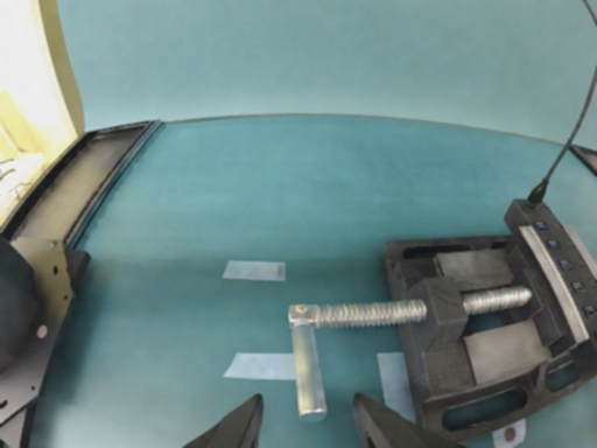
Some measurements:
Report the depth value at the black usb plug @ (538, 195). Measure in inches. Round it. Write numbers in words.
seven inches

Report the depth value at the spot at pixel (86, 165). Measure in inches. Round it. Write numbers in words.
fourteen inches

Report the depth value at the grey drill press vise @ (483, 364). Measure in inches. Round it. Write numbers in words.
five inches

Report the depth value at the spot at pixel (261, 166). Measure in inches. Round it. Write numbers in words.
thirteen inches

Report the depth value at the spot at pixel (301, 147). Measure in inches. Round it. Write numbers in words.
fourteen inches

Report the depth value at the spot at pixel (70, 420). Measure in inches. Round it. Write numbers in words.
five inches

